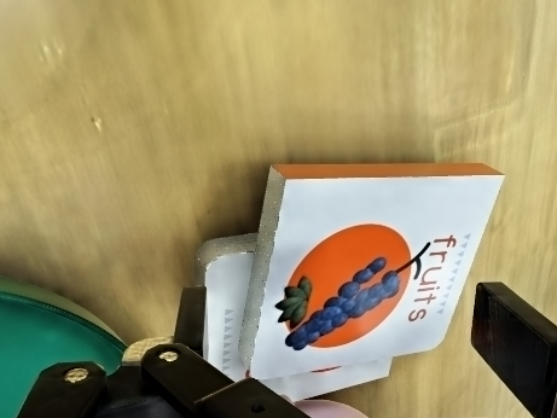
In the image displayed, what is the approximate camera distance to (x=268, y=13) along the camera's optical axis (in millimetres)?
176

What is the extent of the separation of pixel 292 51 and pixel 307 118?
2.7 centimetres

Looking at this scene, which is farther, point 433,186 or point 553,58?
point 553,58

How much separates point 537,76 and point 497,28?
0.120 feet

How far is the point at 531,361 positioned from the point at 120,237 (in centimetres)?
13.4

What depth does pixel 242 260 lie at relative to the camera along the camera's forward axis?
7.94 inches

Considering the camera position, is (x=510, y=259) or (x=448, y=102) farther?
(x=510, y=259)

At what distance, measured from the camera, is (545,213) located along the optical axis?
0.952 ft

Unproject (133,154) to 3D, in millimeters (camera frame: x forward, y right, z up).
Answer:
(177, -50, 19)

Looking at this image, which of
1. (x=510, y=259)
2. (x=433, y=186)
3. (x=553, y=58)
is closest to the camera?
(x=433, y=186)

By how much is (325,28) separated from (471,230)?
10.6cm

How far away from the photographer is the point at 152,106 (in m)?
0.173

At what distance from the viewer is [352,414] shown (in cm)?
25.9

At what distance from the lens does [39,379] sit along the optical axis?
0.103 meters

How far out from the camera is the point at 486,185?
0.724 feet

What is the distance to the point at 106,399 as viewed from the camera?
10.6 cm

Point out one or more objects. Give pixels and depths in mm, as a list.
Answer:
- white board book [359,250]: 207 mm

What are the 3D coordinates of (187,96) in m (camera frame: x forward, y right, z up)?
(0.176, -0.031, 0.038)
